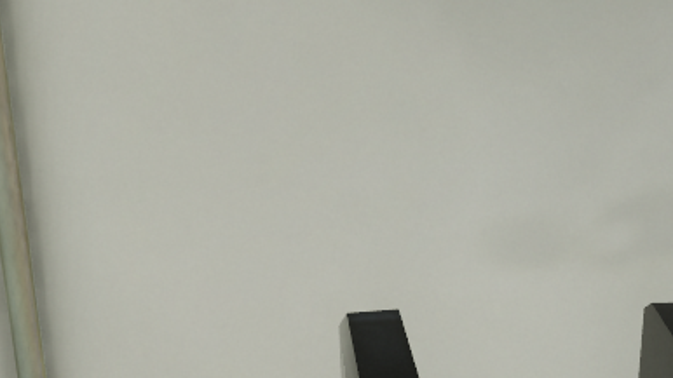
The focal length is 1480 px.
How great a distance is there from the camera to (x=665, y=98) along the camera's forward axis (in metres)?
0.257

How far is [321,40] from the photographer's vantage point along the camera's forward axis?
0.241 m

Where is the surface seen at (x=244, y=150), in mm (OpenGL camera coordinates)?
(-15, 6, -244)

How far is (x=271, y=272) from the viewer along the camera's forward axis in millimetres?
252

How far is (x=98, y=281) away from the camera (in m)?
0.246

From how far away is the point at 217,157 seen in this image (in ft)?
0.799

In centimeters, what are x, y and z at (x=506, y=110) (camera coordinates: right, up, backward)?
(2.9, 1.3, -25.1)

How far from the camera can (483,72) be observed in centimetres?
24.8

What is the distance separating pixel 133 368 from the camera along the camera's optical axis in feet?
0.830

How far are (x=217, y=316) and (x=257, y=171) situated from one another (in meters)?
0.027

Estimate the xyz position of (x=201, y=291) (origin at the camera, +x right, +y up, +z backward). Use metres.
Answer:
(-0.023, -0.017, -0.251)

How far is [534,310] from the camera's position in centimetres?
26.6

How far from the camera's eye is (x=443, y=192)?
0.254 metres
